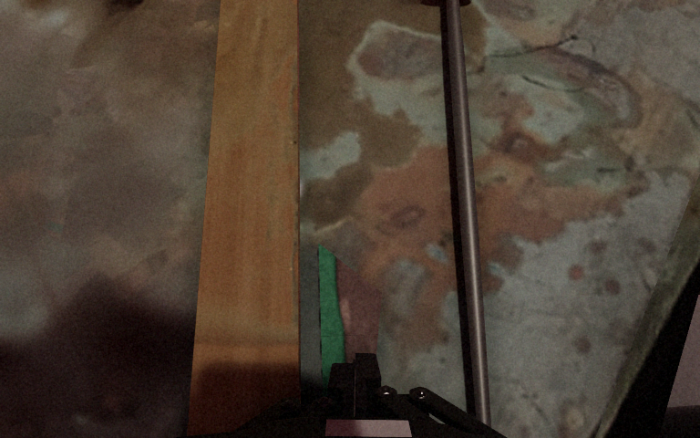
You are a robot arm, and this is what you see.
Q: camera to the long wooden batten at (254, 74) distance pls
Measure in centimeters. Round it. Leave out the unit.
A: 21
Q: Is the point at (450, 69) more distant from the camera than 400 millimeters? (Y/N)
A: N
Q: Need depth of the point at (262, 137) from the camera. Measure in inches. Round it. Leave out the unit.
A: 8
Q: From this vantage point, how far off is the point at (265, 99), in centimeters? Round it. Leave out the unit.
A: 21
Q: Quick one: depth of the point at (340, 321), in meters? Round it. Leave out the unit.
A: 0.18
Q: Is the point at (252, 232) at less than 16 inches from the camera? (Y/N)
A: Y
